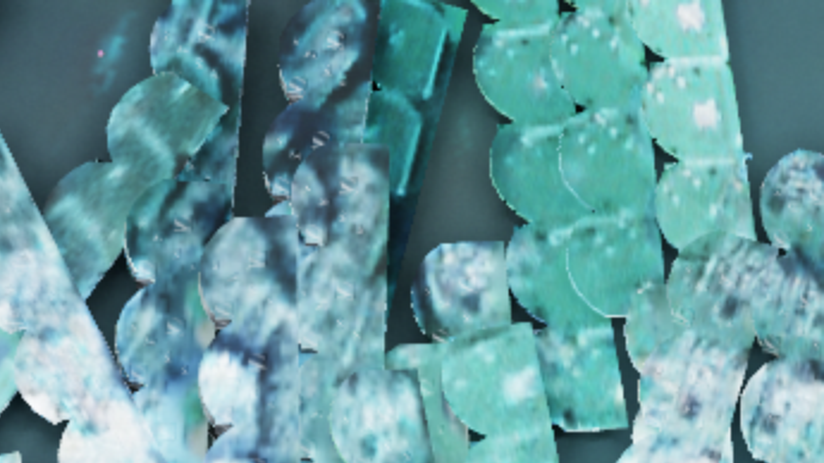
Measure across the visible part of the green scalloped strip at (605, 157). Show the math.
True size ≈ 2.3 cm
Opposite edges: (559, 161), (653, 154)
Size in pixels = √((653 − 559)² + (161 − 154)²) = 94 px
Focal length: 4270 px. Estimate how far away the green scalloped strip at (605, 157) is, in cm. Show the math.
Depth = focal length × true size / size in pixels = 4270 × 2.3 / 94 = 104.5 cm
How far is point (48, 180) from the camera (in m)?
1.010
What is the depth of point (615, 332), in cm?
98.8
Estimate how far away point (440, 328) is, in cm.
98.5
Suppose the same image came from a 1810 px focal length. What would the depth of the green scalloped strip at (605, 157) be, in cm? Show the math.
Depth = focal length × true size / size in pixels = 1810 × 2.3 / 94 = 44.3 cm
